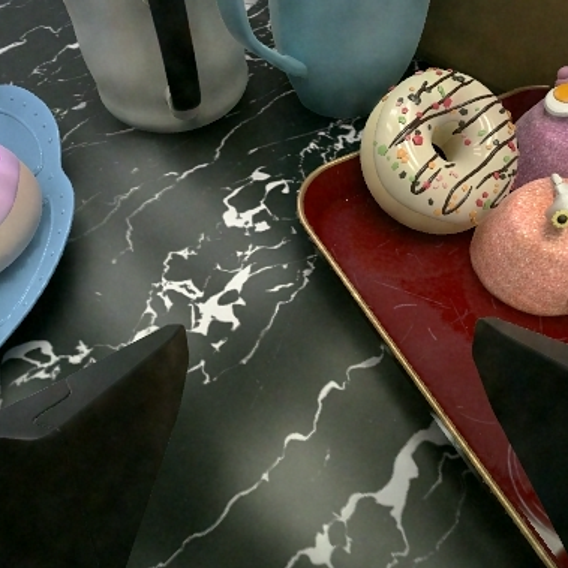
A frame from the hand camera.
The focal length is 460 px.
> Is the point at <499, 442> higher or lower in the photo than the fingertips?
lower
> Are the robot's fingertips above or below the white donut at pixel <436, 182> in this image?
below
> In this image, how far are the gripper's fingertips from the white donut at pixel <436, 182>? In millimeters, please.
99
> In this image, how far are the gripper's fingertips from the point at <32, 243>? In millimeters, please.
156
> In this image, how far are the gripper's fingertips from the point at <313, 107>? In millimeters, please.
183
